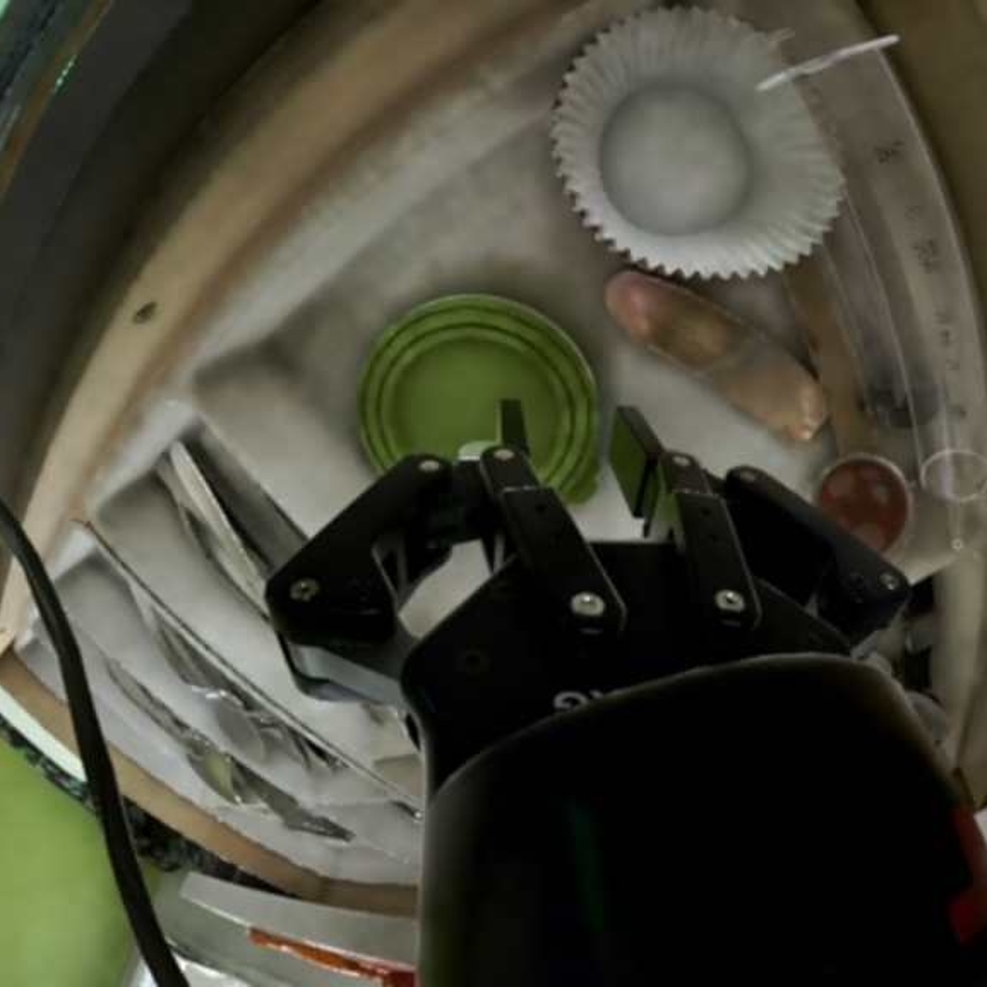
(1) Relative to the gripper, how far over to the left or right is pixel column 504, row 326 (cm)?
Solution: Left: 2.0 cm
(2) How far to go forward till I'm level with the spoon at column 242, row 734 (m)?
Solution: 0.022 m
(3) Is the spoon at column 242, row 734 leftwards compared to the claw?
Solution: Yep
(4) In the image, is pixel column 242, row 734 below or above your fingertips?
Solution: Below
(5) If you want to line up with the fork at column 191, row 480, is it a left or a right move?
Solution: Left
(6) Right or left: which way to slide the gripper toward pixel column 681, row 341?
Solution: Right
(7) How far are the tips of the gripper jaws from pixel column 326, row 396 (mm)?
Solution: 100 mm
